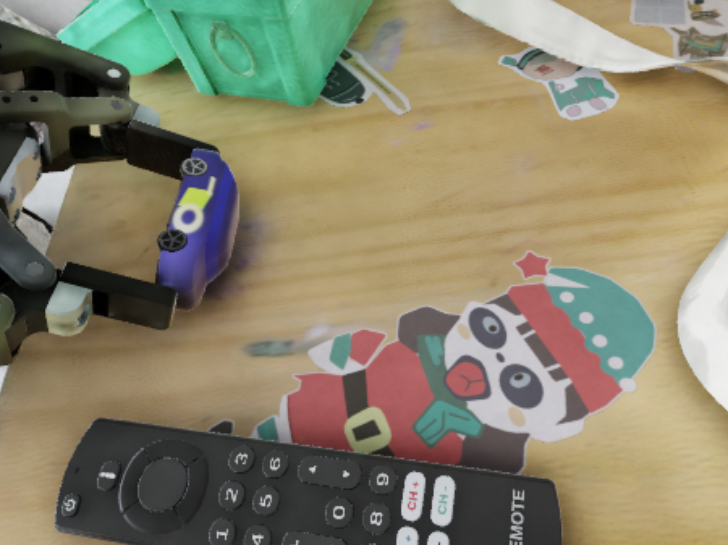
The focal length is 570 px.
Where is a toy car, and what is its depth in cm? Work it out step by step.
Pixel: (201, 212)
Endpoints: (168, 221), (232, 242)
Span in the image = √((232 - 168)² + (242 - 221)²) = 67 px
Physical span ≈ 2.7 cm
Distance from the camera = focal length · physical span / span in the image = 570 · 2.7 / 67 = 23.0 cm
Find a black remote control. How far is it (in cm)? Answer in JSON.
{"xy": [421, 506], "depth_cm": 16.1}
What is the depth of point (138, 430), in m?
0.187
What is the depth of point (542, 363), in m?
0.198
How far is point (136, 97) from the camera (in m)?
0.319
